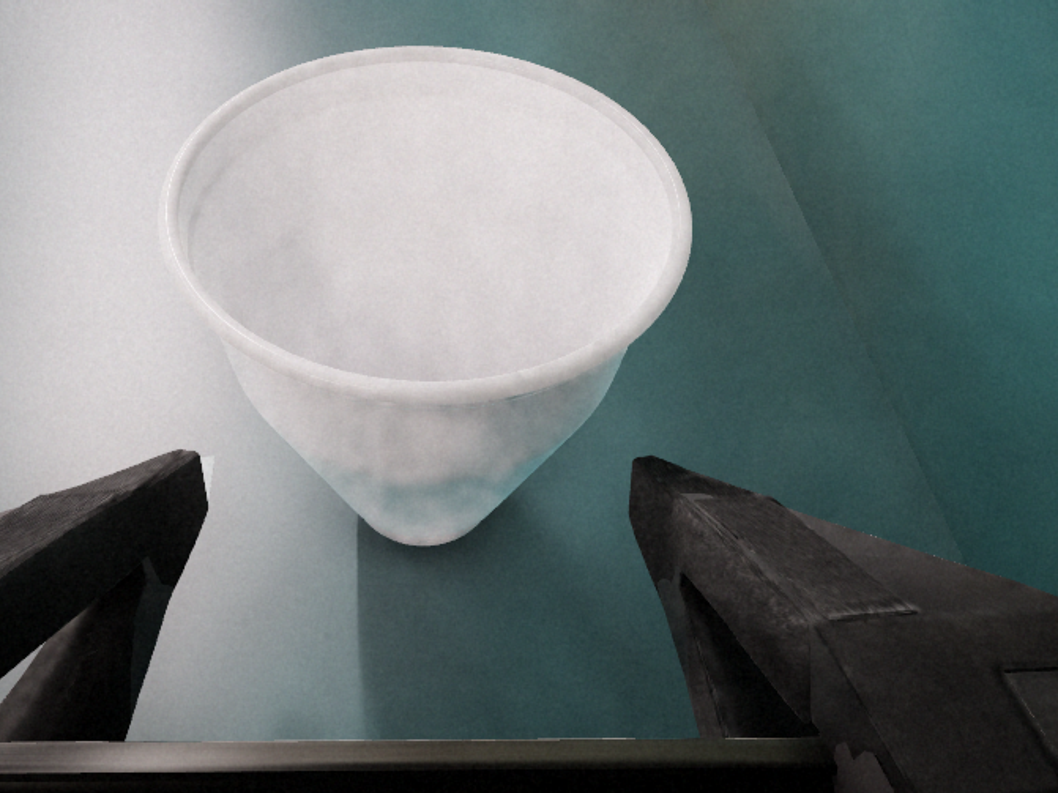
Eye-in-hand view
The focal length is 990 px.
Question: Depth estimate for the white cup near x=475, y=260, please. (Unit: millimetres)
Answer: ~197 mm.

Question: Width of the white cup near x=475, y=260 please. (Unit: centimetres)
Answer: ~7.9 cm.

